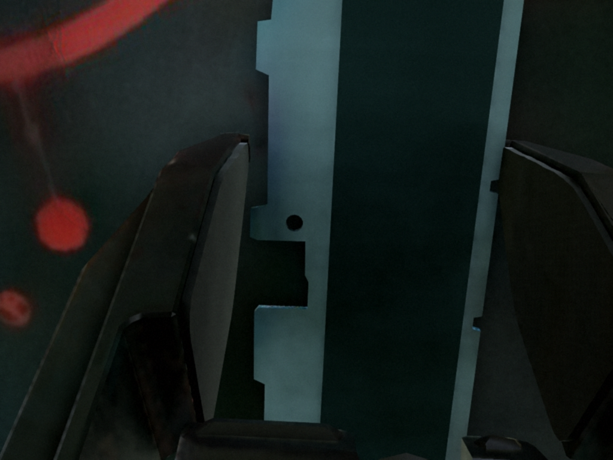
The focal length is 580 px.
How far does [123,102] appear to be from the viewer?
13.1cm

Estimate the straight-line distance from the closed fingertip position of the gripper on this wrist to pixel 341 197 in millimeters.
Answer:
12

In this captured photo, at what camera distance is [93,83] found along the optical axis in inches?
5.13

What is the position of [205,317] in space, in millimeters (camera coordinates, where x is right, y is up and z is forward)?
(-12, -11, 71)

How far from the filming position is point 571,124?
13.2 cm

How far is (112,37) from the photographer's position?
129 mm

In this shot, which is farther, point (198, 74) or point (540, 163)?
point (198, 74)

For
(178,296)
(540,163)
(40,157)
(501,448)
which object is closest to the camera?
(501,448)

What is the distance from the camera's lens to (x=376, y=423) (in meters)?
0.12

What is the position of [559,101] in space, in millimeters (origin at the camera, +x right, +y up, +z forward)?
(58, 29, 131)

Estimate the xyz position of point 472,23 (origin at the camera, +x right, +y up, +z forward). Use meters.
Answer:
(0.028, 0.035, 0.097)

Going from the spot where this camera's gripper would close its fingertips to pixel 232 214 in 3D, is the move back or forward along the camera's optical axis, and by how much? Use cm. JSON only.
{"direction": "back", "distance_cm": 1.9}

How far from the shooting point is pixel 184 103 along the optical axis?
0.13 metres

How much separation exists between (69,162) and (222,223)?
70mm

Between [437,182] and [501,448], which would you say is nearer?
[501,448]

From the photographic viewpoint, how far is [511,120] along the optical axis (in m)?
0.13

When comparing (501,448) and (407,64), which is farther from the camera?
(407,64)

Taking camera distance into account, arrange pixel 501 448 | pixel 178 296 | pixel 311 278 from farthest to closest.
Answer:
pixel 311 278
pixel 178 296
pixel 501 448

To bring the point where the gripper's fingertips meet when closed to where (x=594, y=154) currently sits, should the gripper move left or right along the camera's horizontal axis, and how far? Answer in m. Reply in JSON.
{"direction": "right", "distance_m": 0.053}

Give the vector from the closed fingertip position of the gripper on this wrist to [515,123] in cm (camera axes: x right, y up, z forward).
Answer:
(3.5, 0.9, 2.4)

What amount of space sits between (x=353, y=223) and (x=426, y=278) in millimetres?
18

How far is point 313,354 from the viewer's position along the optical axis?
0.383 feet

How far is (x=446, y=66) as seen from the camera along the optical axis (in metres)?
0.10

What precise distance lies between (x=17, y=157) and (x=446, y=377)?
10.7 centimetres

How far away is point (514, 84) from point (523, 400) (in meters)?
0.08

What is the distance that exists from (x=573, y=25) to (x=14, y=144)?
0.426ft
